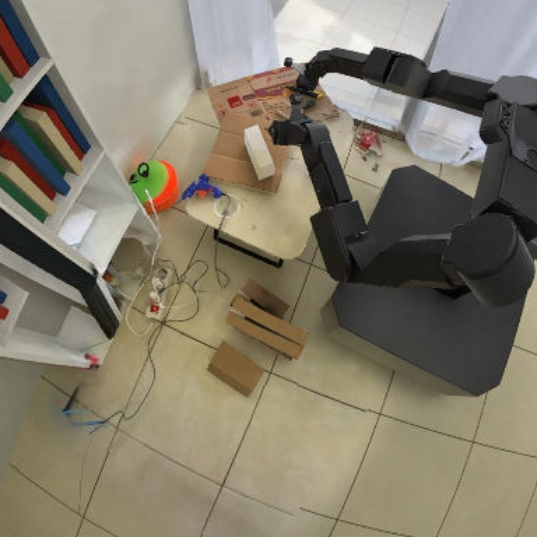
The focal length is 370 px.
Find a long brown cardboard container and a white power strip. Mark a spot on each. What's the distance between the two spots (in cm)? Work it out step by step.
Long brown cardboard container: at (249, 325), depth ≈ 109.2 cm
White power strip: at (165, 274), depth ≈ 125.1 cm
Offset in the image plane ≈ 32.3 cm
Depth offset = 125.1 − 109.2 = 15.9 cm
Total distance = √(offset in the image plane² + depth offset²) = √(32.3² + 15.9²) = 36.0 cm
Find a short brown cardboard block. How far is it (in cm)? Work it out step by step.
Pixel: (223, 362)
Edges: (214, 354), (257, 384)
Size in pixels = √((257 − 214)² + (384 − 354)²) = 52 px
True size ≈ 16.6 cm
Distance = focal length × true size / size in pixels = 370 × 16.6 / 52 = 118.1 cm
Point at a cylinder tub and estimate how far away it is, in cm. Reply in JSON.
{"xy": [126, 252], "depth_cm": 120.5}
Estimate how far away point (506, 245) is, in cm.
46.6
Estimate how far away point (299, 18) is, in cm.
216.1
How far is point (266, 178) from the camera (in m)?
1.158
